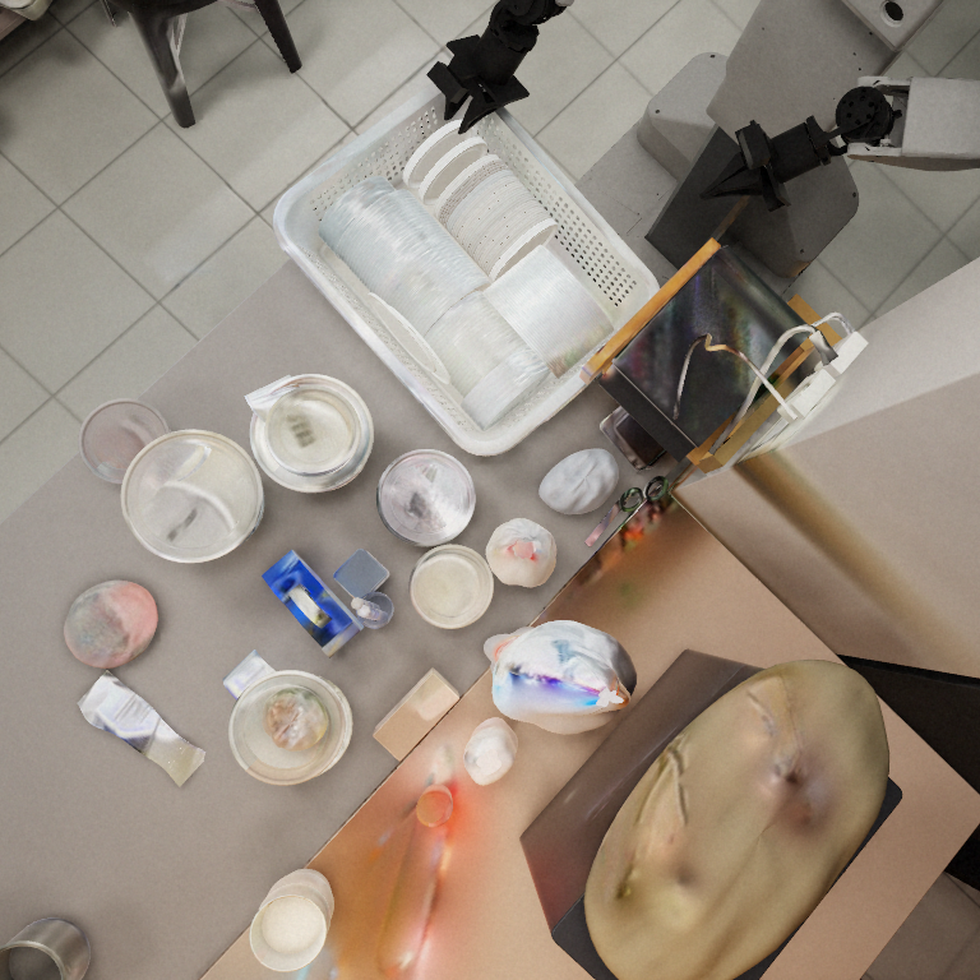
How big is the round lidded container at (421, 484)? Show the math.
Real size ≈ 13.1 cm
Edge pixels: (376, 498), (475, 498)
Apparent size = 475 - 376 = 99 px
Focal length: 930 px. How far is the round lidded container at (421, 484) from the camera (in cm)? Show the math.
Depth = focal length · real size / apparent size = 930 · 13.1 / 99 = 123.1 cm
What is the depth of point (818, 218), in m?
1.975
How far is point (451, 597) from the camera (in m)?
1.238
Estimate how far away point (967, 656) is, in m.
0.990
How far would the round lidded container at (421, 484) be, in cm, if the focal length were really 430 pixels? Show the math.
Depth = focal length · real size / apparent size = 430 · 13.1 / 99 = 56.9 cm
